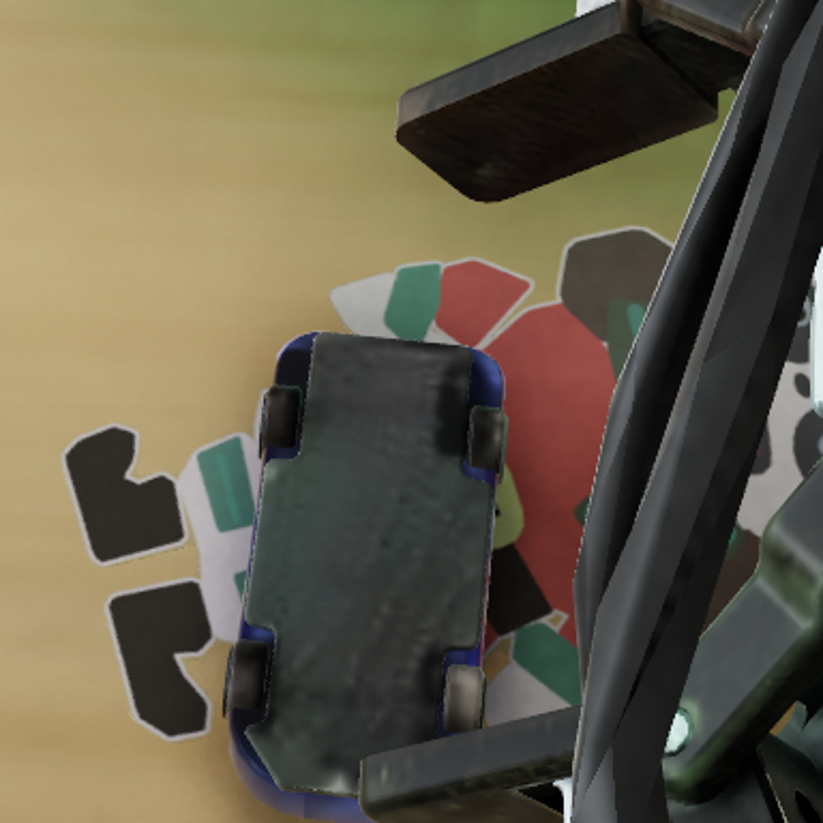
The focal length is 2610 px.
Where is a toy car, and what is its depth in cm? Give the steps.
Pixel: (386, 539)
Edges: (341, 822), (390, 338)
Span in the image = √((390 - 341)² + (822 - 338)²) = 486 px
Physical span ≈ 6.8 cm
Distance from the camera = focal length × physical span / span in the image = 2610 × 6.8 / 486 = 36.5 cm
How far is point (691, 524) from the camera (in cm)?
15.0
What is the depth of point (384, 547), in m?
0.341
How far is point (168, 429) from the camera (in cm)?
37.5
